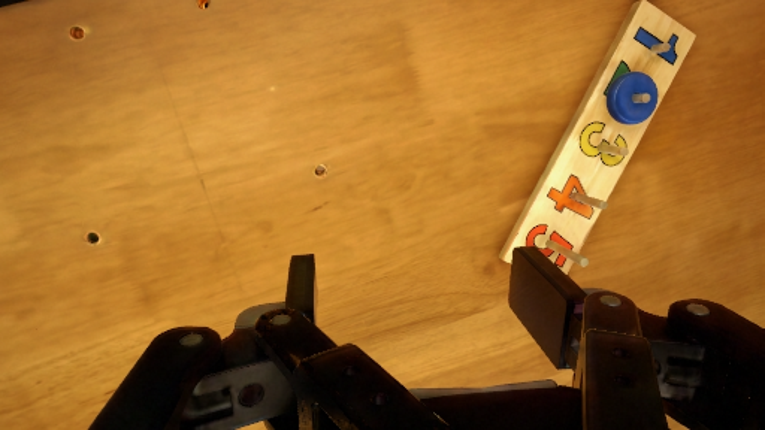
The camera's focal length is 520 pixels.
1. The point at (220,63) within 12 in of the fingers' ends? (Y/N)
Y
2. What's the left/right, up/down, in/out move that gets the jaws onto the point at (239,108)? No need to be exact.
left 3 in; up 1 in; forward 8 in
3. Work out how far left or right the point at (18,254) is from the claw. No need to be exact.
left 9 in
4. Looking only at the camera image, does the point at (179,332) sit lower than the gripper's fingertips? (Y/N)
Y
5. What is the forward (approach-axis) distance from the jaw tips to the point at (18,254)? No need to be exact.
approximately 8 in
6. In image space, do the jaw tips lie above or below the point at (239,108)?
below
